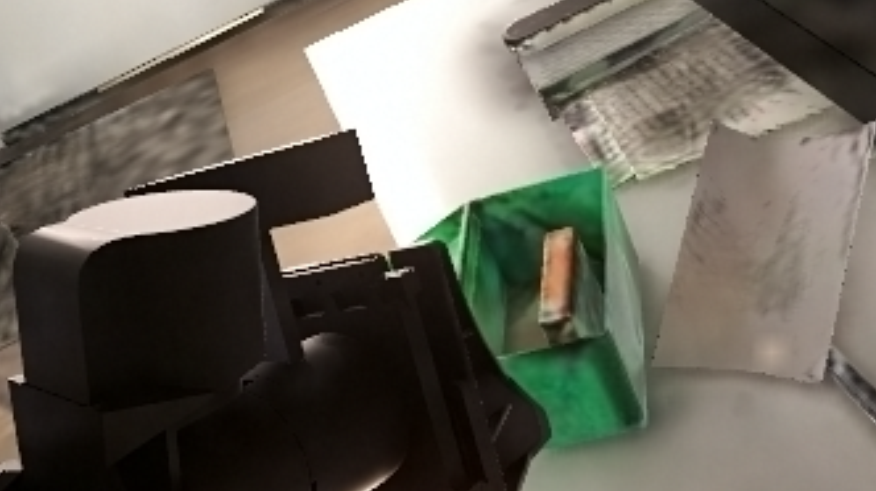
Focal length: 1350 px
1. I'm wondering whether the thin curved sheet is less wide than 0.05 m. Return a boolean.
False
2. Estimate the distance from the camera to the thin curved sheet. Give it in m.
About 0.702 m
